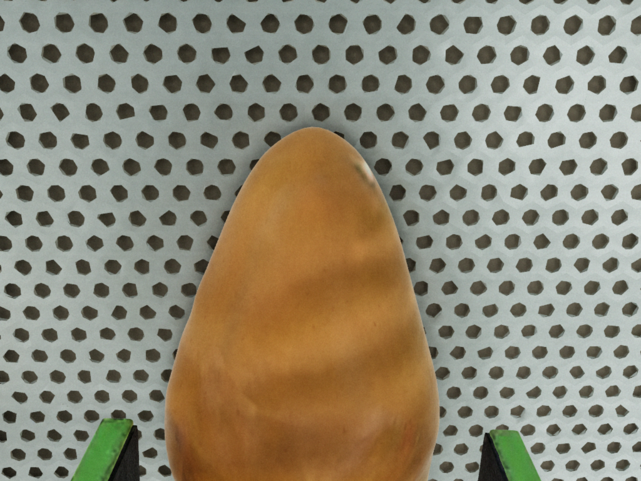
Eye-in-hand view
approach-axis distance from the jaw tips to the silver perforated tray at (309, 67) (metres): 0.025
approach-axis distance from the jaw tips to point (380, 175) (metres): 0.026
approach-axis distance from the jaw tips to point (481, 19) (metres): 0.026
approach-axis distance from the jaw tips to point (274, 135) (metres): 0.027
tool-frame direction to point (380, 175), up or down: up
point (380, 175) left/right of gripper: right
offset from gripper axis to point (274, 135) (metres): 0.009 left / 0.071 up
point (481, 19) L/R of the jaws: right
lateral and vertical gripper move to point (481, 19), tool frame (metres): 0.042 right / 0.099 up
